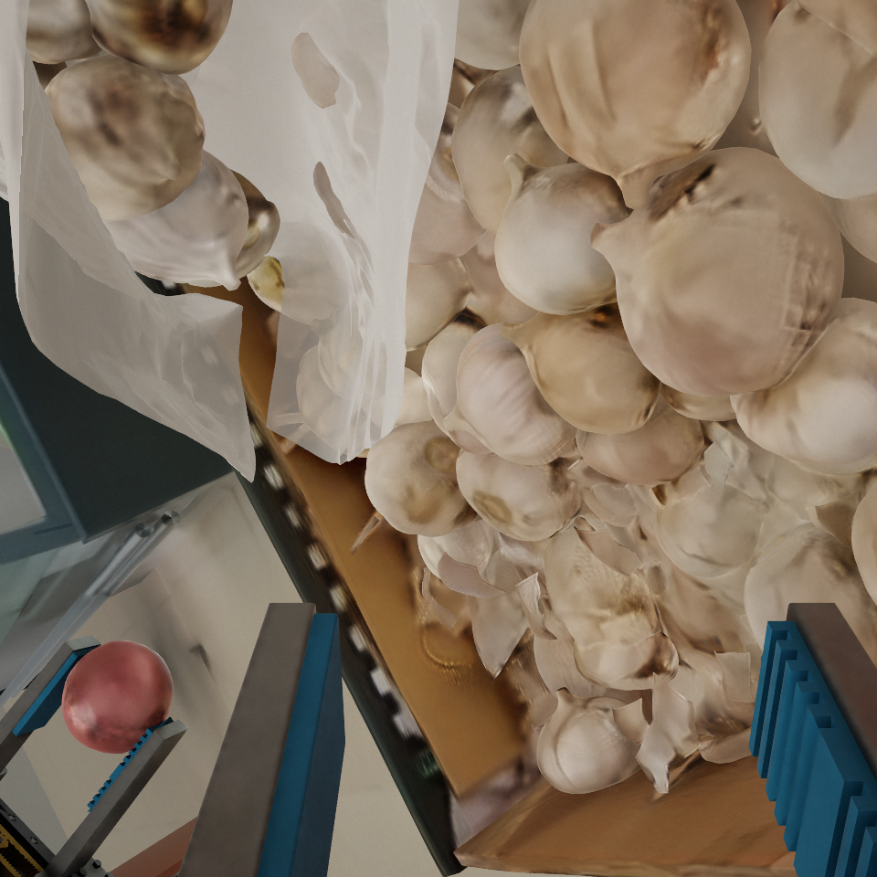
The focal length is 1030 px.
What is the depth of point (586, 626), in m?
0.459
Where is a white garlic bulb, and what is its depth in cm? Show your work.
Pixel: (587, 749)
Edges: (581, 793), (601, 696)
Span in pixels = √((601 - 581)² + (793 - 696)²) = 99 px
Real span ≈ 4.5 cm
Distance from the camera = focal length · real span / span in pixels = 1030 · 4.5 / 99 = 46.8 cm
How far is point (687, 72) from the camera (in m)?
0.264
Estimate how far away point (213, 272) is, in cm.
38.9
